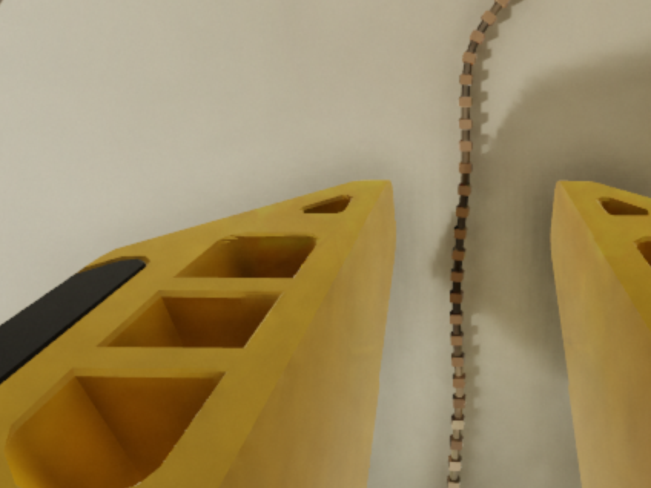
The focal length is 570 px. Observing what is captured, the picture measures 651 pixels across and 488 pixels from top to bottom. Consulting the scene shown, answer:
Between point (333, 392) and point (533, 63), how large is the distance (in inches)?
2.54

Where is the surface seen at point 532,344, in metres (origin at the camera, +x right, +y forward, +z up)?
(0.039, 0.106, -0.018)

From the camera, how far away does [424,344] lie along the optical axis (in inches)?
4.35

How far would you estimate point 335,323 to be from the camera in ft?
0.194

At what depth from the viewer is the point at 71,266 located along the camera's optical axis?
0.120 meters

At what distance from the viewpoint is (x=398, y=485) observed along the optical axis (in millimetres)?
119

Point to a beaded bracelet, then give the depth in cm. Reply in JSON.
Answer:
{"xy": [456, 361], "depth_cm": 10.7}

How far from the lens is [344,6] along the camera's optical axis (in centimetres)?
9.6

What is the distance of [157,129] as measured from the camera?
0.360ft

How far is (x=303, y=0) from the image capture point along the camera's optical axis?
0.097 metres

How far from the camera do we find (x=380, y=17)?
0.095 m

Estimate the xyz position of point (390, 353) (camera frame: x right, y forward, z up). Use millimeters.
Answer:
(14, 112, -19)
